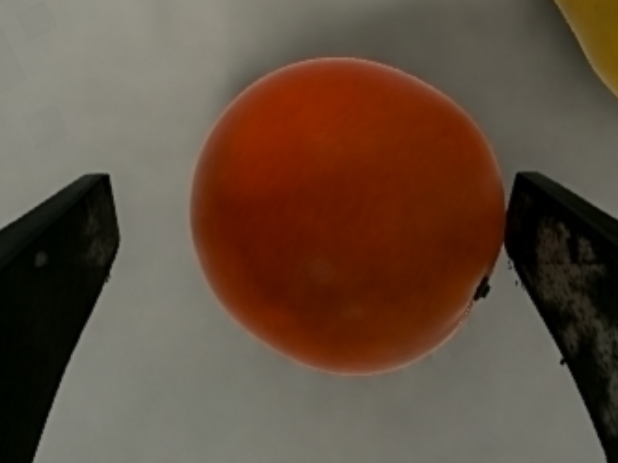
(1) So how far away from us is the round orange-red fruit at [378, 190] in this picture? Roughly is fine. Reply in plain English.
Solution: Looking through the camera, the round orange-red fruit at [378, 190] is about 0.09 metres away.
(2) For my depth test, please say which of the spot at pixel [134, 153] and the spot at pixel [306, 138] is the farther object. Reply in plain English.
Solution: Between the spot at pixel [134, 153] and the spot at pixel [306, 138], the greater distance from the camera belongs to the spot at pixel [134, 153].
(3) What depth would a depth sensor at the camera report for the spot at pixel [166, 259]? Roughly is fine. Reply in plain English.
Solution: The distance from the camera to the spot at pixel [166, 259] is 0.17 metres.
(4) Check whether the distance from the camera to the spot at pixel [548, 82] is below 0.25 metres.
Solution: Yes
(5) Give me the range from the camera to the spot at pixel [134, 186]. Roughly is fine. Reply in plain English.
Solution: The spot at pixel [134, 186] sits 0.16 metres from the camera.
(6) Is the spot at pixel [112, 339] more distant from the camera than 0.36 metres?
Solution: No
